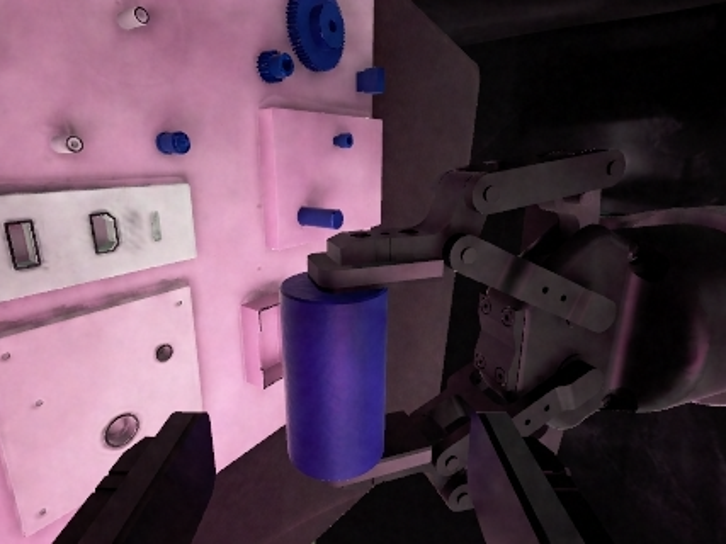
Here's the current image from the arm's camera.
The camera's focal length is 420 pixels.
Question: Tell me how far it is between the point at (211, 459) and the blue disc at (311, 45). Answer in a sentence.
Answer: Measured in 3D, the distance from the point at (211, 459) to the blue disc at (311, 45) is 315 millimetres.

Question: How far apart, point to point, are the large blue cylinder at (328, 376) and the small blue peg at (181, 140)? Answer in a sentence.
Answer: A straight line from the large blue cylinder at (328, 376) to the small blue peg at (181, 140) would be 189 millimetres long.

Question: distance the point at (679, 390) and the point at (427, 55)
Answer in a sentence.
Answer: The vector from the point at (679, 390) to the point at (427, 55) has a length of 471 millimetres.

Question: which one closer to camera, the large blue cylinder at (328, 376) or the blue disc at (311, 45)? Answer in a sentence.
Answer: When the large blue cylinder at (328, 376) and the blue disc at (311, 45) are compared by distance to the camera, the closer is the large blue cylinder.

